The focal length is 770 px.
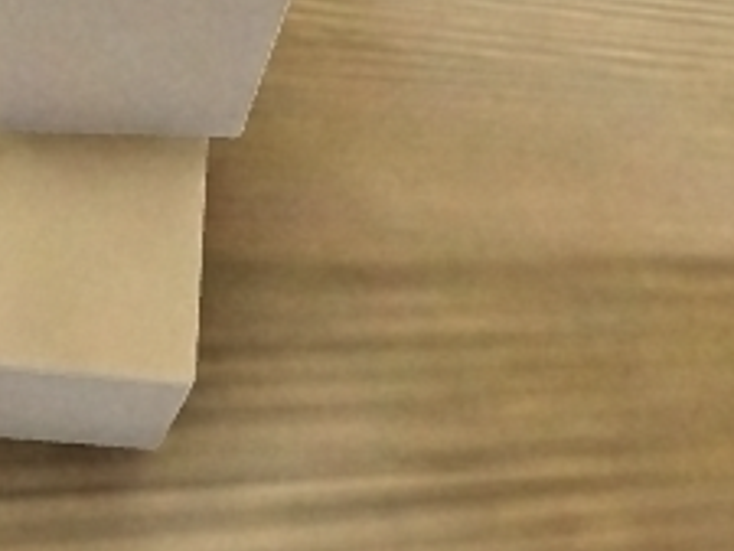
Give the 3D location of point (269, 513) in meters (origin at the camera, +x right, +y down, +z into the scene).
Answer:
(-0.012, 0.028, 0.096)

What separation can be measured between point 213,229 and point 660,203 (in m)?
0.081

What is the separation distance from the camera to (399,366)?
4.37 inches

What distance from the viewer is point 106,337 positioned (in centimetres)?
7.3

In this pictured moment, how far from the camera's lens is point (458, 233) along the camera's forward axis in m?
0.126

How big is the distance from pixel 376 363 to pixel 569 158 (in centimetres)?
5.8

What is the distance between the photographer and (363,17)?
0.468 ft

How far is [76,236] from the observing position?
0.252ft

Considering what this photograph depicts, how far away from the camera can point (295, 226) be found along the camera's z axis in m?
0.116

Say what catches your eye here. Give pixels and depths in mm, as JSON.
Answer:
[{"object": "wooden base block", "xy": [4, 249], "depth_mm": 73}]

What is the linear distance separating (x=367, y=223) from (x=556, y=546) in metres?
0.050

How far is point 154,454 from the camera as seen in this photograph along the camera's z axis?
0.307ft

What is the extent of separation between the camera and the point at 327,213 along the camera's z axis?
0.390 feet

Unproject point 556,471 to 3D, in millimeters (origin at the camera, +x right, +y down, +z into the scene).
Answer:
(24, 25, 112)

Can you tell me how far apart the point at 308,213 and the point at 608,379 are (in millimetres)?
50
